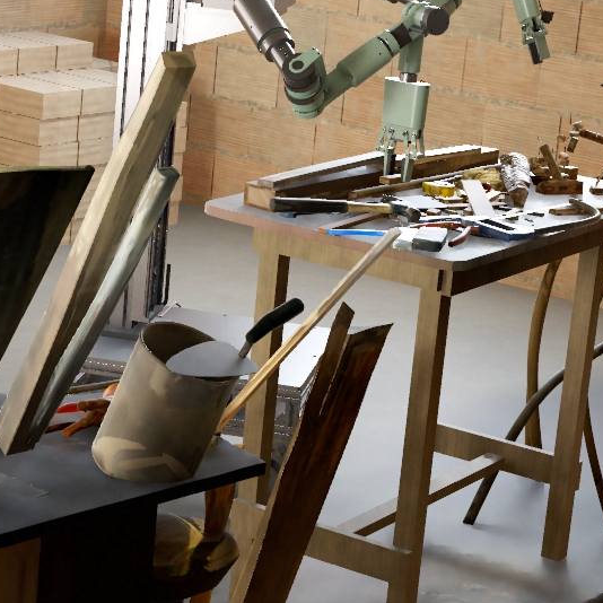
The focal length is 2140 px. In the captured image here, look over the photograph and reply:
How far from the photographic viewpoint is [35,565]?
3.423 m

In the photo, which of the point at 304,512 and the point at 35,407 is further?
the point at 304,512

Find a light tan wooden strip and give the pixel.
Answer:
(376, 253)

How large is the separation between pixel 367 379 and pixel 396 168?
0.824 meters

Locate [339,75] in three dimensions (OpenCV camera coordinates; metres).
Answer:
(0.076, -0.454, 4.299)

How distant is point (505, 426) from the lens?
590.6 cm

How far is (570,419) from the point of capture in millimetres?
4859

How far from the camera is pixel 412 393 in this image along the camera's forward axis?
4.208 meters

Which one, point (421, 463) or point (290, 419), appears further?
point (290, 419)

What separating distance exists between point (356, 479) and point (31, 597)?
2.004 meters

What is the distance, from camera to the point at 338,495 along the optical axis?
523.5 centimetres

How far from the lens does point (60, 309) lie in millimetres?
3368

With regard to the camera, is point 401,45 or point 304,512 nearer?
point 304,512

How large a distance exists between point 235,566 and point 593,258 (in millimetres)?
1053

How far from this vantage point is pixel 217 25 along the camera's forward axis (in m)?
4.848

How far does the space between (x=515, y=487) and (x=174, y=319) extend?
96.5 centimetres

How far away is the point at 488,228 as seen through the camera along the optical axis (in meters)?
4.188

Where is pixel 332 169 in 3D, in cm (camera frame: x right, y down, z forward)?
(6.4, -26.9, 438.5)
